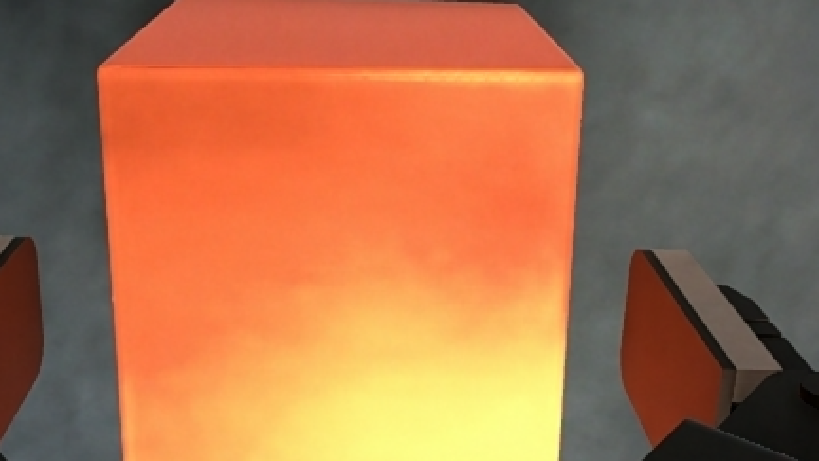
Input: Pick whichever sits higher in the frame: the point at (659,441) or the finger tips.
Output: the finger tips
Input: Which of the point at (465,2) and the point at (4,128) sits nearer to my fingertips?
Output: the point at (465,2)
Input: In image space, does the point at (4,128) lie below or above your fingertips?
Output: above
